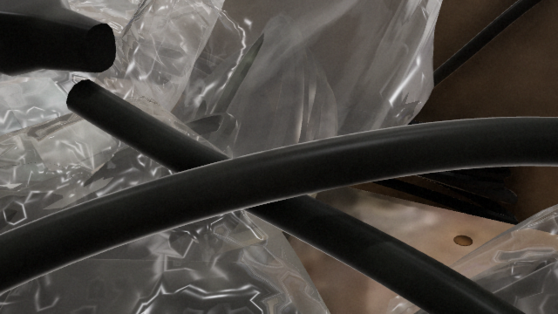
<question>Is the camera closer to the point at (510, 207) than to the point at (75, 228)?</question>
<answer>no</answer>
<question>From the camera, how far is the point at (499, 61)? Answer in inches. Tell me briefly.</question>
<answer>The camera depth at the point at (499, 61) is 6.3 inches.</answer>
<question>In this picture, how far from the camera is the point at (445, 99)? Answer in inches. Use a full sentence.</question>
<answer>The camera is separated from the point at (445, 99) by 6.8 inches.</answer>
